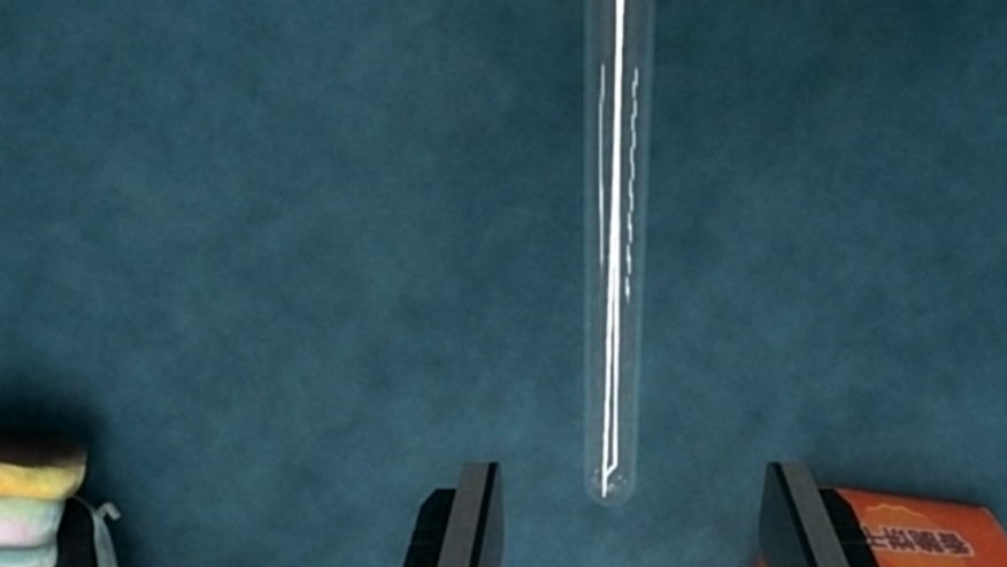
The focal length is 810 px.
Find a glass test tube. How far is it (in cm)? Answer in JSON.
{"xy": [620, 309], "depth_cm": 25.9}
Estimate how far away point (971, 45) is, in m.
0.240
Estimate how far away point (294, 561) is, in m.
0.336
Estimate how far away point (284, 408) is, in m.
0.300
